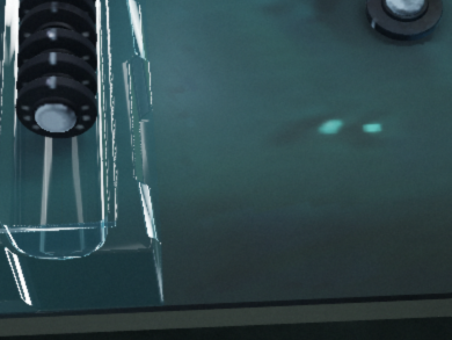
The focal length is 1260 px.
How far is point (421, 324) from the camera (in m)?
1.32
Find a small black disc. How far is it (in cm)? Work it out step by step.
Position in the image: (389, 7)
Edge pixels: (365, 7), (442, 7)
Span in the image = 442 - 365 = 77 px
Physical span ≈ 3.6 cm
Depth = focal length * physical span / span in the image = 1260 * 3.6 / 77 = 58.9 cm
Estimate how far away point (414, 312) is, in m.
0.55
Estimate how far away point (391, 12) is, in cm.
59.3
